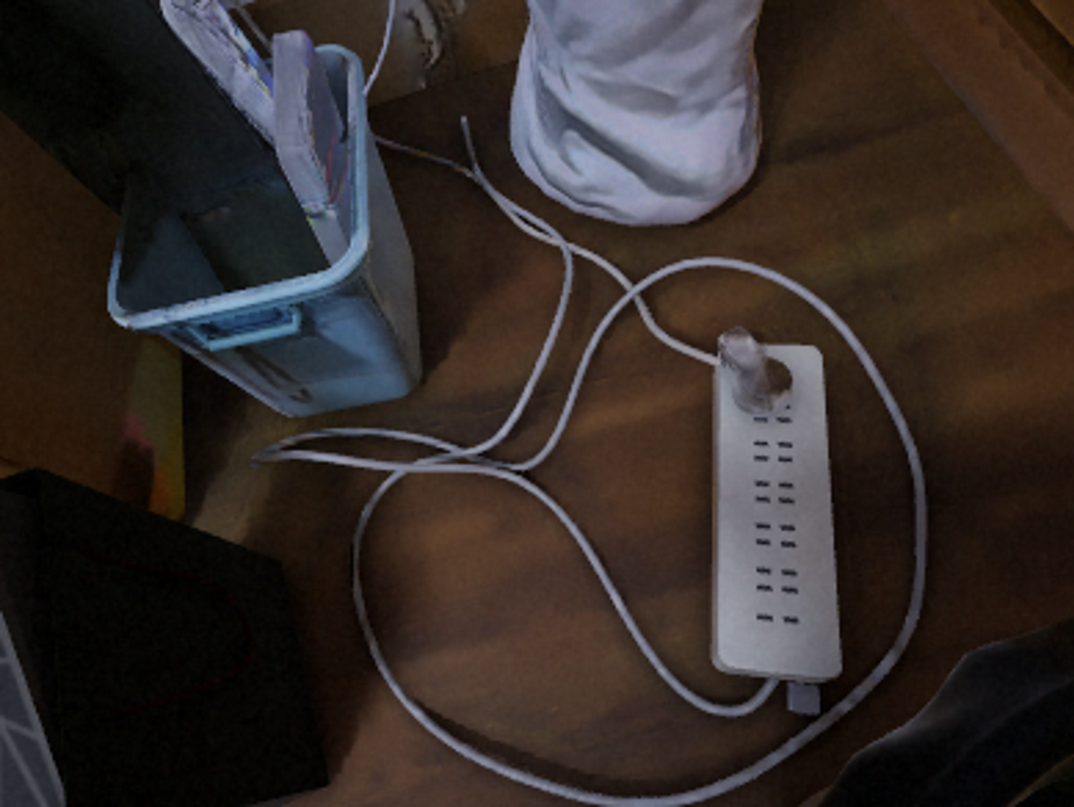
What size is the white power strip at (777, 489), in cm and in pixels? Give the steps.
Actual size ≈ 21.0 cm
Endpoints: (777, 346), (777, 677)
Size in the image = 677 - 346 = 331 px
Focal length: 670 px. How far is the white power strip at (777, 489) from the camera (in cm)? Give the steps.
Depth = focal length × actual size / size in the image = 670 × 21.0 / 331 = 42.5 cm
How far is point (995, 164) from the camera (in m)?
0.511
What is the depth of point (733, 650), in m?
0.379
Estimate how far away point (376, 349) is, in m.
0.438
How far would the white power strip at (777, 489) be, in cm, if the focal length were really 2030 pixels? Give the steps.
Depth = focal length × actual size / size in the image = 2030 × 21.0 / 331 = 128.8 cm
